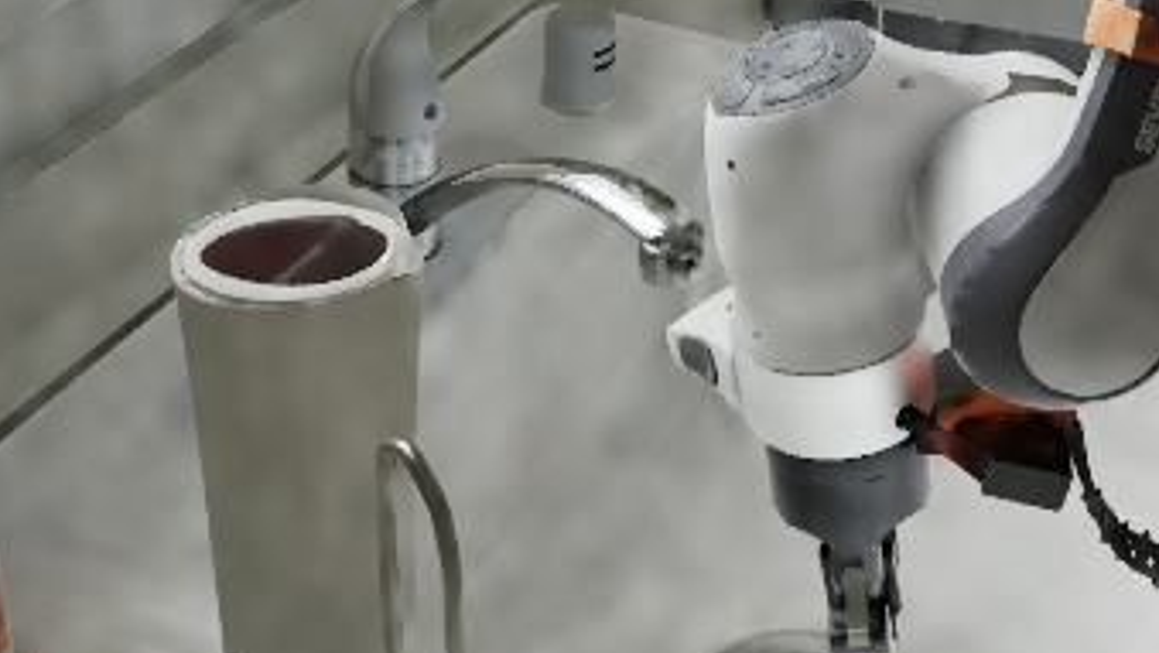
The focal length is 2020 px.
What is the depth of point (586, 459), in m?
1.149
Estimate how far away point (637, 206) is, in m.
0.789
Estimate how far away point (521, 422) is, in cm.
106.1
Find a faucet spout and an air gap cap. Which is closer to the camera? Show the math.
Faucet spout: pixel (589, 182), depth ~ 81.2 cm
Air gap cap: pixel (582, 73), depth ~ 114.6 cm
Depths: 81.2 < 114.6
Closer to the camera: faucet spout
